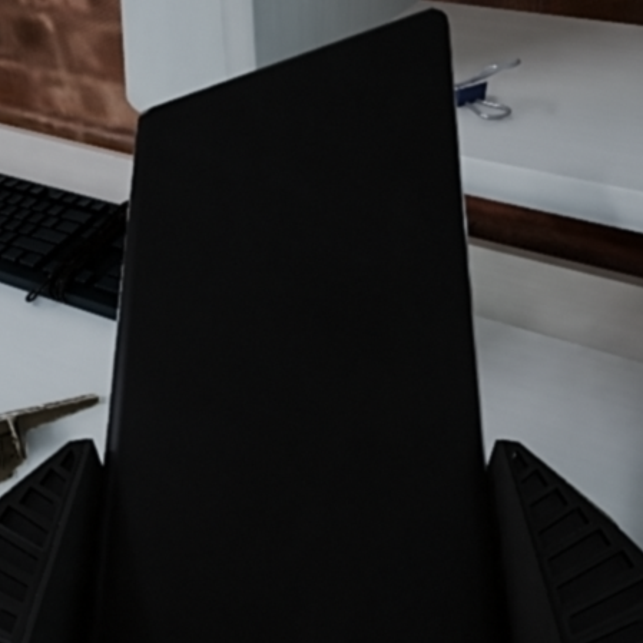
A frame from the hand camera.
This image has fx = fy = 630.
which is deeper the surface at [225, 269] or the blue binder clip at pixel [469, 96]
Out of the surface at [225, 269] and the blue binder clip at pixel [469, 96], the one further from the camera is the blue binder clip at pixel [469, 96].
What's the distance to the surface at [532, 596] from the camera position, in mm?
The range from the camera to the surface at [532, 596] is 99 mm.
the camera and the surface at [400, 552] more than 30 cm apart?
No
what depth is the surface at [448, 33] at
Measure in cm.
The estimated depth of the surface at [448, 33] from the camera is 17.3 cm.
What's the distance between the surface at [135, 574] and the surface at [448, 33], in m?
The distance of the surface at [135, 574] from the surface at [448, 33] is about 0.152 m.
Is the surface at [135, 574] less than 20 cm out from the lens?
Yes
